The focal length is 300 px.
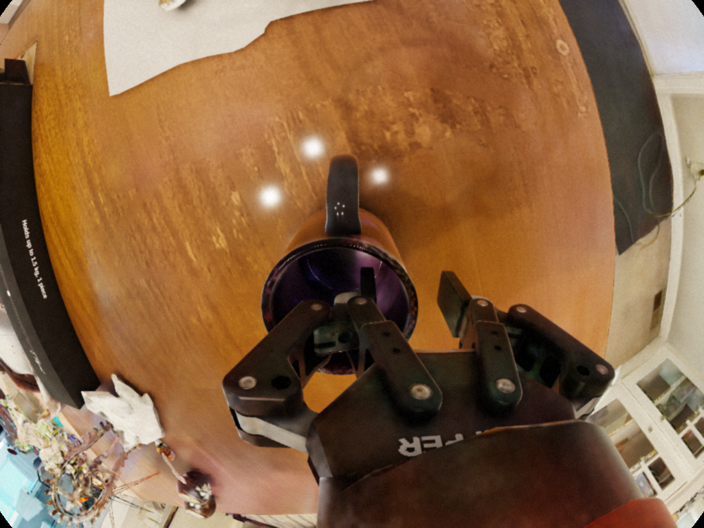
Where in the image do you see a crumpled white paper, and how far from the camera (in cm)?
[137, 410], 29.9 cm

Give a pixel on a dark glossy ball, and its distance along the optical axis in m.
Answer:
[199, 481], 0.358 m

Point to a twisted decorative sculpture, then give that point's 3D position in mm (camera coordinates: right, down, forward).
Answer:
(97, 460), at (-384, 298, 258)

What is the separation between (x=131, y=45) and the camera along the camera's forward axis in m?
0.165

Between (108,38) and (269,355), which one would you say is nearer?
(269,355)

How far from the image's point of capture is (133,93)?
0.607 ft

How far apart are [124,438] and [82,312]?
207mm

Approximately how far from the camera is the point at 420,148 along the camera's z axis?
0.685 feet

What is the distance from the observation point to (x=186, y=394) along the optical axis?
0.307 metres

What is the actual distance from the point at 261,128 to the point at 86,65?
0.229 metres

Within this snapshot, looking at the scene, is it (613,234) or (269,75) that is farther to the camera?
(613,234)

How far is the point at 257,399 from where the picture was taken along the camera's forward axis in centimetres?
7.2

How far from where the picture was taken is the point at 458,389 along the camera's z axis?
7.9cm

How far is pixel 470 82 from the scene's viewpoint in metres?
0.188

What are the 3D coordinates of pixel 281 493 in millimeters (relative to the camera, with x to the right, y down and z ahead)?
(-122, 396, 395)

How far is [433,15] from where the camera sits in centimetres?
16.8

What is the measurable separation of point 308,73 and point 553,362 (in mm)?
237

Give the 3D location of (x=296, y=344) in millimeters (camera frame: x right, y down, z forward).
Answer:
(-19, 27, 97)

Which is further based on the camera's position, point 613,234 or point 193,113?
point 613,234

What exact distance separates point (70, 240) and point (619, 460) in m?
0.434
